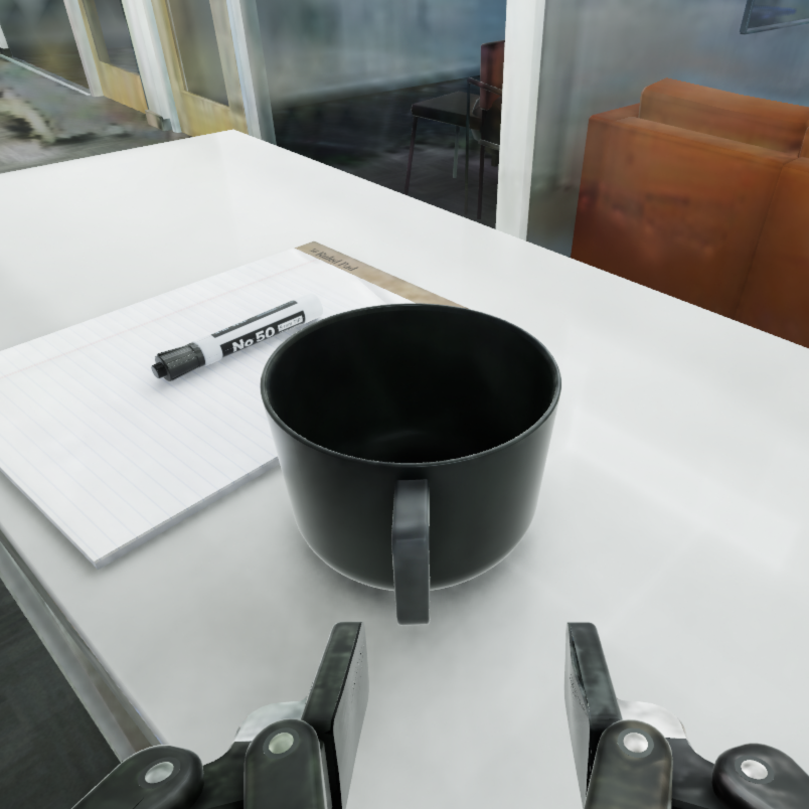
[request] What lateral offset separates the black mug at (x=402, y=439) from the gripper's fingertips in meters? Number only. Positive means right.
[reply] -0.042
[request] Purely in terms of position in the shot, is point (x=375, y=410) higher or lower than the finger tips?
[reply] Higher.
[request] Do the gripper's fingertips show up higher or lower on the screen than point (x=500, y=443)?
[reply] Lower.
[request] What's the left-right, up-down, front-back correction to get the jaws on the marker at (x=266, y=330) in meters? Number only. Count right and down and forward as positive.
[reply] [-0.142, -0.042, +0.302]
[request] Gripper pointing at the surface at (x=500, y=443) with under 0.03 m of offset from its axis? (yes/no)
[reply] Yes.
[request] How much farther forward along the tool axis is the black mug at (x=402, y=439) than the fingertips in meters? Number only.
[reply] 0.216
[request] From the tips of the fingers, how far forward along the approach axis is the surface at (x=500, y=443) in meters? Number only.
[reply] 0.203
